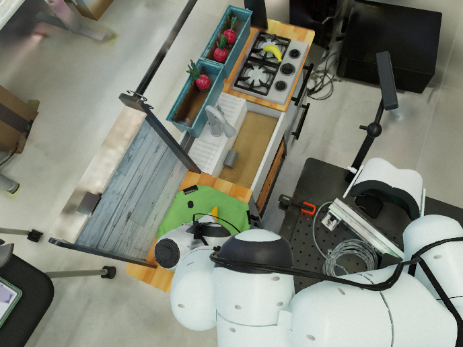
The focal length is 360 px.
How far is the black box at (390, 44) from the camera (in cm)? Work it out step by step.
True span ≈ 47.7 cm
Edge pixels: (344, 35), (436, 54)
Span in pixels = √((436 − 344)² + (54 − 35)²) = 94 px
Depth = focal length × true span / span in pixels = 360 × 47.7 / 94 = 182.7 cm
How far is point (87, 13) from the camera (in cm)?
236.2
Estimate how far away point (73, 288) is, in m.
1.698
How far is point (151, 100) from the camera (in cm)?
210.0
